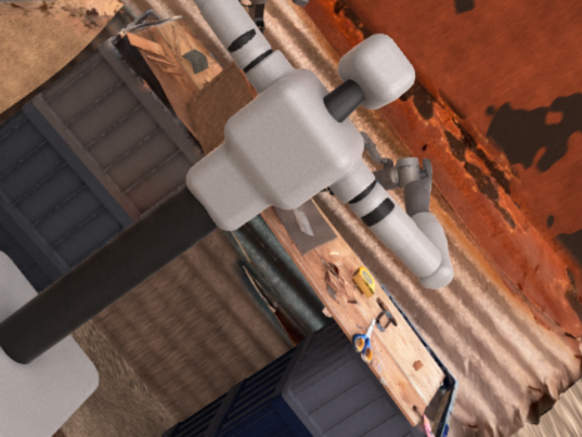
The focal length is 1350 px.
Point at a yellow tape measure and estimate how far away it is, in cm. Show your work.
Pixel: (362, 281)
Edges: (354, 270), (371, 295)
Apparent span = sqrt((371 - 354)^2 + (295 - 270)^2) = 30 px
Real span: about 8.8 cm
Depth = focal length * real span / apparent span = 1350 * 8.8 / 30 = 396.0 cm
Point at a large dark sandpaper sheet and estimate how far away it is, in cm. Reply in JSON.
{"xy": [320, 233], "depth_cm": 382.7}
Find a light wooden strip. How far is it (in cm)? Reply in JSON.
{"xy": [158, 51], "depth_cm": 364.8}
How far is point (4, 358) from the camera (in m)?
3.412
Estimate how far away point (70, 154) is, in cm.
361.6
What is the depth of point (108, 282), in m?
3.303
